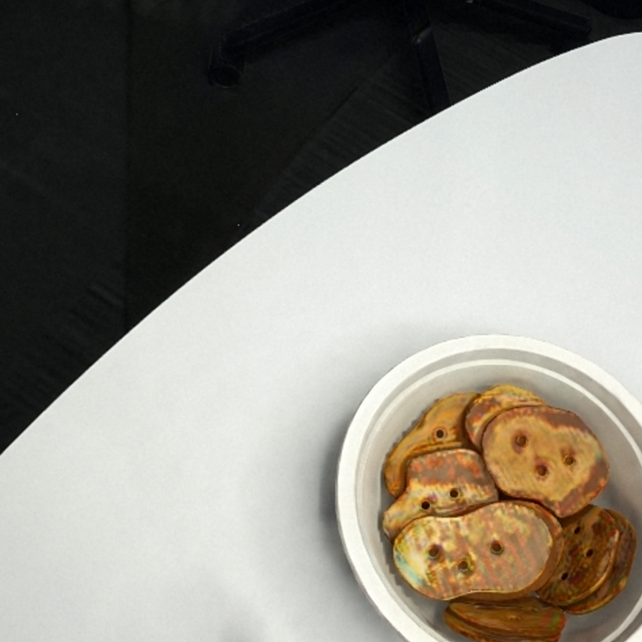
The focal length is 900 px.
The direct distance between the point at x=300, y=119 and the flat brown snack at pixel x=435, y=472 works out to 1.16 meters.
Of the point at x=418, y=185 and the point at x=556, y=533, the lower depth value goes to the point at x=556, y=533.
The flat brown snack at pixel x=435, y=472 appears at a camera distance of 0.41 meters.
